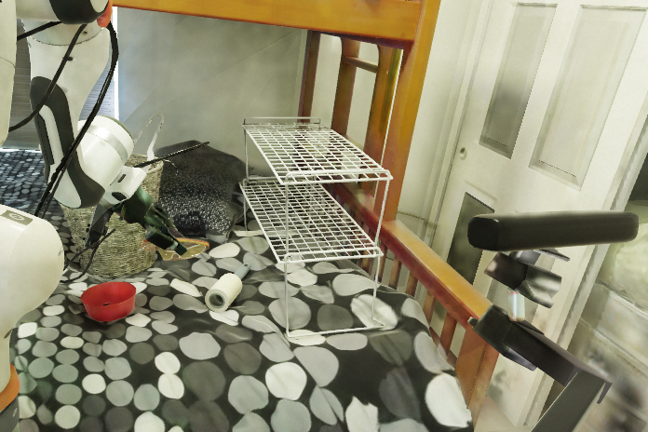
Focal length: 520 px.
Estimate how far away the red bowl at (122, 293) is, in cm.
115.6
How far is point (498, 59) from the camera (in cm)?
225.6
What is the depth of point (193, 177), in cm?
168.2
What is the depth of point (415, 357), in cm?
115.3
